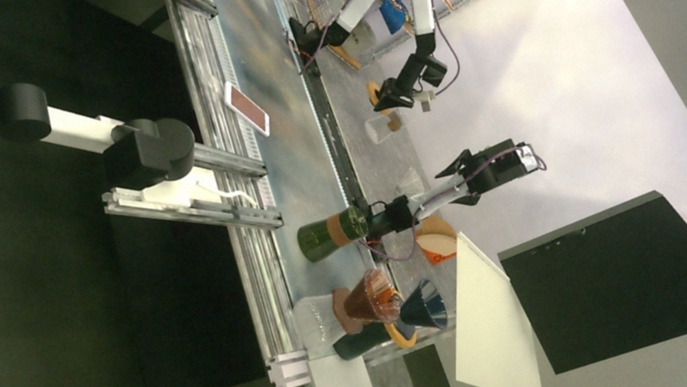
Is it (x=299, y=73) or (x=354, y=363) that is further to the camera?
(x=299, y=73)

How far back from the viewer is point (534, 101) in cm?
217.5

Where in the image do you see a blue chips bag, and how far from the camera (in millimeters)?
(390, 10), 1836 millimeters

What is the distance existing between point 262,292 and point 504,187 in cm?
140.2

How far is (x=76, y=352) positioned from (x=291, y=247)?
2.512 ft

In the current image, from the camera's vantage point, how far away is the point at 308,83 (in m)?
1.653

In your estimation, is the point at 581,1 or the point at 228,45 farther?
the point at 581,1

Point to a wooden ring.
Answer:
(400,343)

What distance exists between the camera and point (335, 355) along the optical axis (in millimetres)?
1135

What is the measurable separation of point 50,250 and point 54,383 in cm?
36.6

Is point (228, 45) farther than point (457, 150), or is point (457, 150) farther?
point (457, 150)

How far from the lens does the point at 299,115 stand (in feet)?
4.924

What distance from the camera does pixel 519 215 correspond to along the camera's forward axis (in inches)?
84.56

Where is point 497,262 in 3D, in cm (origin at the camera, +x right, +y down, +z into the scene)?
(59.2, 26.6, 216.4)

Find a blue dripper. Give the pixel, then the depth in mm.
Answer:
(434,312), 1126 mm

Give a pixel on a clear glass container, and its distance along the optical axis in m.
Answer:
(377, 124), 1.903 m

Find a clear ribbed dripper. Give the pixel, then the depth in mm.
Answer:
(410, 185), 1866 mm

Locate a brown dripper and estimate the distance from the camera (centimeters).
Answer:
(351, 304), 101.7 centimeters

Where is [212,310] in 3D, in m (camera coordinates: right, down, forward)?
(-0.355, 0.317, 1.531)

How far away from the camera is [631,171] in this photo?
1984 mm

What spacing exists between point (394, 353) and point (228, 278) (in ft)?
2.109

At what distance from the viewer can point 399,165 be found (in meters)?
2.073

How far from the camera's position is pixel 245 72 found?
134.0cm
